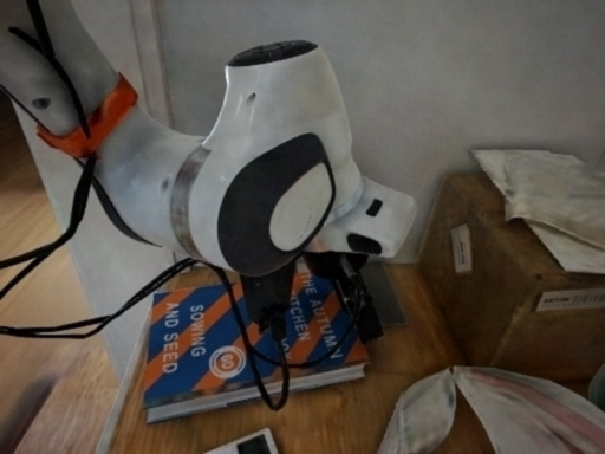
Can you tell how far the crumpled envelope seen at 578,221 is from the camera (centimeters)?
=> About 37.9 centimeters.
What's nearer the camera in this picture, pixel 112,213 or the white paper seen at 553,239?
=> Pixel 112,213.
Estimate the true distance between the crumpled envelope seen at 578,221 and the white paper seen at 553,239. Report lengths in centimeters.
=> About 4.9 centimeters.
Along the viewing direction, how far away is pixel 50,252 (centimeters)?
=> About 28.5 centimeters.
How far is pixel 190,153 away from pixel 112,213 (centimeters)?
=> About 9.5 centimeters.
